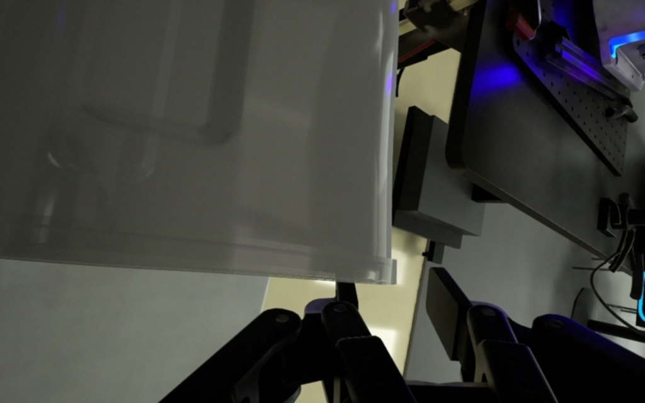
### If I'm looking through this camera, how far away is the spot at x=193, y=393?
The depth is 8.5 centimeters.

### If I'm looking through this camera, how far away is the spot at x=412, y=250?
The depth is 163.3 centimeters.

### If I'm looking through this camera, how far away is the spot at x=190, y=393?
The depth is 8.5 centimeters.

